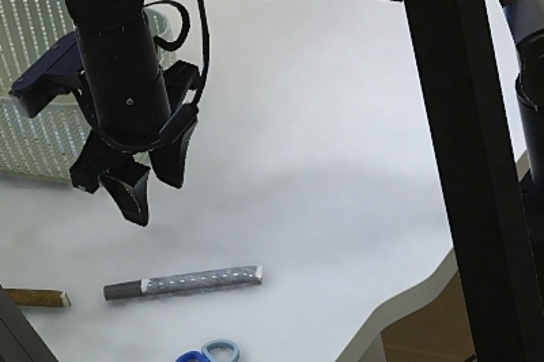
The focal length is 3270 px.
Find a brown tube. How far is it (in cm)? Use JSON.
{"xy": [56, 300], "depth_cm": 264.9}
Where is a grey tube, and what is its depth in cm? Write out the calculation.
Pixel: (248, 274)
Endpoints: (141, 288), (262, 272)
Size in the image = sqrt((262 - 141)^2 + (288 - 272)^2) = 122 px
Actual size ≈ 9.9 cm
Distance from the camera = focal length * actual size / size in the image = 3270 * 9.9 / 122 = 265.4 cm
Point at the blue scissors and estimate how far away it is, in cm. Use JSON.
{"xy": [222, 343], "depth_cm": 257.4}
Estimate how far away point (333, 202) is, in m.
2.716
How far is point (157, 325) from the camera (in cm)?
261.7
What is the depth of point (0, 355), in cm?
205.1
